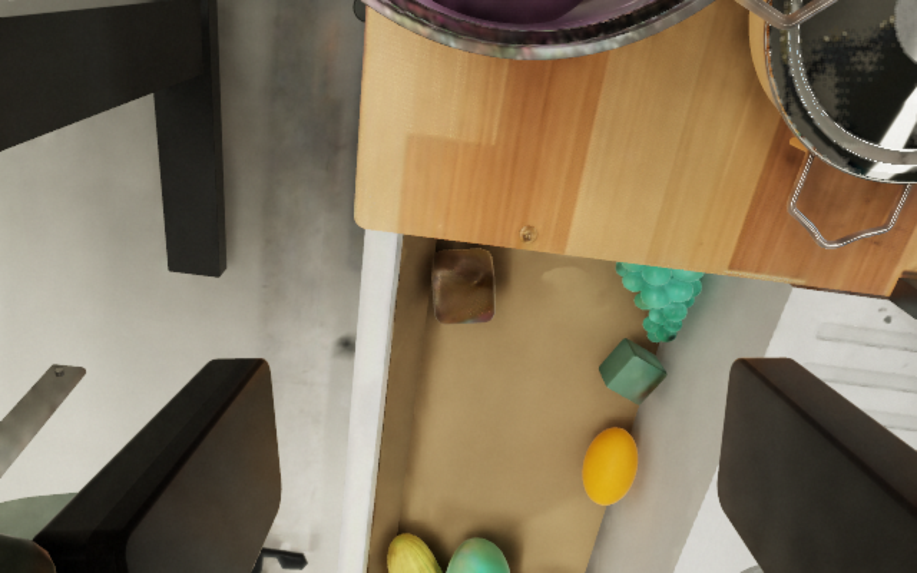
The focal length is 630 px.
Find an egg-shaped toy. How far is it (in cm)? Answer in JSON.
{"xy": [606, 483], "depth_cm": 35.9}
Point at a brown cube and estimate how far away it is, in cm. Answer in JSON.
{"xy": [460, 274], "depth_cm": 29.7}
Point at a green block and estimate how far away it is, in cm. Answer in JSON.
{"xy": [634, 363], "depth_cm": 33.7}
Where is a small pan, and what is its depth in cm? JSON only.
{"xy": [896, 209], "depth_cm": 19.4}
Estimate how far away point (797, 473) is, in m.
0.065
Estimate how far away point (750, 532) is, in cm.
7.6
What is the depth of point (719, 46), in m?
0.197
